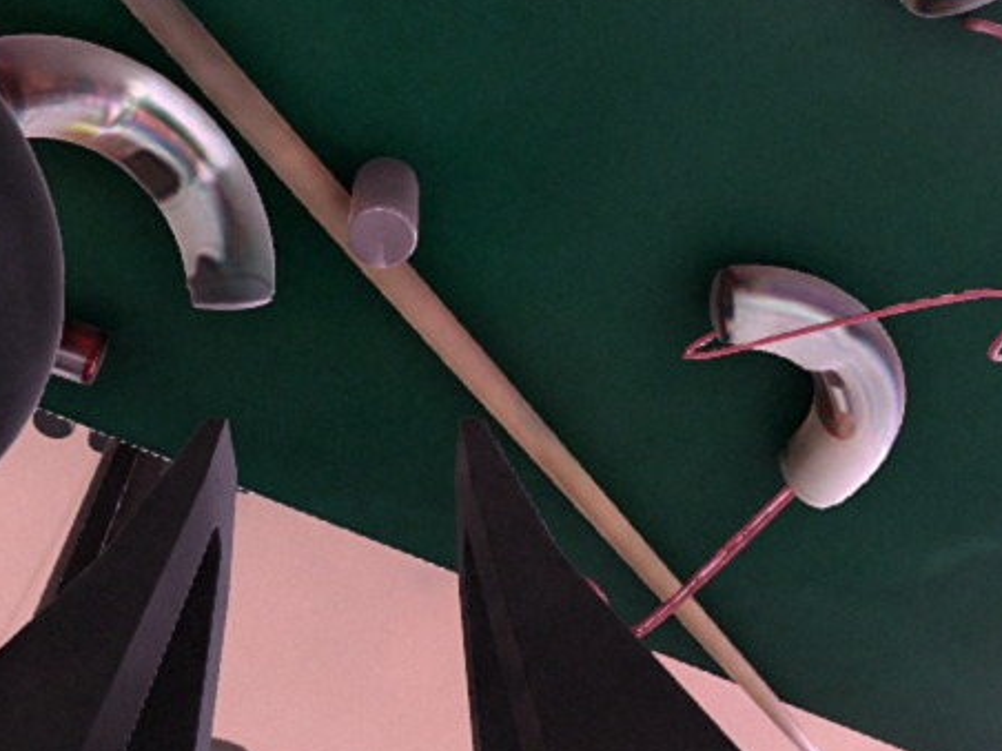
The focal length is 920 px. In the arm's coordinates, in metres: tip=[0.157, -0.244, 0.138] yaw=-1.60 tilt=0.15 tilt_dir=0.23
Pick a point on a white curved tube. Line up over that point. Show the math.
White curved tube: pixel (834, 428)
Where the gripper would land: (362, 290)
Offset right in the image ≈ 0.087 m
Offset up in the image ≈ -0.019 m
Image right, in the arm's axes = (cos(yaw), sin(yaw)) = (cos(-1.60), sin(-1.60)) = (-0.029, -1.000)
Image up, in the arm's axes = (-sin(yaw), cos(yaw)) = (1.000, -0.029)
Move = offset right × image right + offset up × image up = 0.087 × (-0.029, -1.000) + (-0.019) × (1.000, -0.029) = (-0.022, -0.086) m
Goal = tip + move = (0.157, -0.244) + (-0.022, -0.086) = (0.135, -0.330) m
Distance to move = √((-0.022)² + (-0.086)²) = 0.089 m
Lined up to begin with (within 0.02 m)? 0.089 ≥ 0.02, so no
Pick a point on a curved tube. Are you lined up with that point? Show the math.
Curved tube: pixel (60, 76)
Where the gripper would land: (362, 290)
Offset right in the image ≈ -0.039 m
Offset up in the image ≈ 0.047 m
Image right, in the arm's axes = (cos(yaw), sin(yaw)) = (cos(-1.60), sin(-1.60)) = (-0.029, -1.000)
Image up, in the arm's axes = (-sin(yaw), cos(yaw)) = (1.000, -0.029)
Move = offset right × image right + offset up × image up = -0.039 × (-0.029, -1.000) + 0.047 × (1.000, -0.029) = (0.048, 0.038) m
Goal = tip + move = (0.157, -0.244) + (0.048, 0.038) = (0.205, -0.206) m
Distance to move = √(0.048² + 0.038²) = 0.061 m
Lined up (within 0.02 m)? 0.061 ≥ 0.02, so no
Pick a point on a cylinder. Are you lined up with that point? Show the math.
Cylinder: pixel (377, 200)
Where the gripper would land: (362, 290)
Offset right in the image ≈ 0.004 m
Offset up in the image ≈ 0.027 m
Image right, in the arm's axes = (cos(yaw), sin(yaw)) = (cos(-1.60), sin(-1.60)) = (-0.029, -1.000)
Image up, in the arm's axes = (-sin(yaw), cos(yaw)) = (1.000, -0.029)
Move = offset right × image right + offset up × image up = 0.004 × (-0.029, -1.000) + 0.027 × (1.000, -0.029) = (0.027, -0.005) m
Goal = tip + move = (0.157, -0.244) + (0.027, -0.005) = (0.184, -0.249) m
Distance to move = √(0.027² + (-0.005)²) = 0.027 m
Lined up (within 0.02 m)? 0.027 ≥ 0.02, so no
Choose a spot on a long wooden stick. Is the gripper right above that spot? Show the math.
Long wooden stick: pixel (275, 147)
Where the gripper would land: (362, 290)
Offset right in the image ≈ -0.013 m
Offset up in the image ≈ 0.031 m
Image right, in the arm's axes = (cos(yaw), sin(yaw)) = (cos(-1.60), sin(-1.60)) = (-0.029, -1.000)
Image up, in the arm's axes = (-sin(yaw), cos(yaw)) = (1.000, -0.029)
Move = offset right × image right + offset up × image up = -0.013 × (-0.029, -1.000) + 0.031 × (1.000, -0.029) = (0.031, 0.012) m
Goal = tip + move = (0.157, -0.244) + (0.031, 0.012) = (0.188, -0.232) m
Distance to move = √(0.031² + 0.012²) = 0.033 m
Lined up (within 0.02 m)? 0.033 ≥ 0.02, so no
